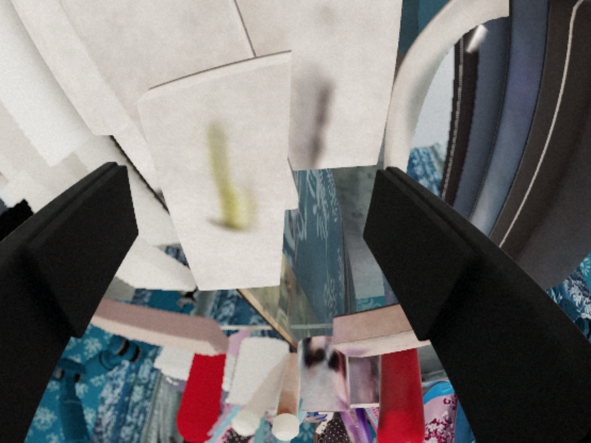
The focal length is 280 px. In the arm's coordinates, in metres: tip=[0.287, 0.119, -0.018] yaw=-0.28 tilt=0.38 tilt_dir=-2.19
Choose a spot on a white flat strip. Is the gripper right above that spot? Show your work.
White flat strip: at (45, 29)
Spot straight below the gripper: (257, 173)
Offset right in the picture ~ -0.067 m
Offset up in the picture ~ 0.048 m
Picture right, in the arm's axes = (cos(yaw), sin(yaw)) = (cos(-0.28), sin(-0.28)) = (0.961, -0.276)
Picture up, in the arm's axes = (-sin(yaw), cos(yaw)) = (0.276, 0.961)
Move = offset right * picture right + offset up * picture up = -0.067 * (0.961, -0.276) + 0.048 * (0.276, 0.961) = (-0.051, 0.065) m
Goal = tip + move = (0.287, 0.119) + (-0.051, 0.065) = (0.236, 0.184) m
Distance to move = sqrt((-0.051)**2 + 0.065**2) = 0.083 m
Lined up (within 0.02 m)? 0.083 >= 0.02, so no
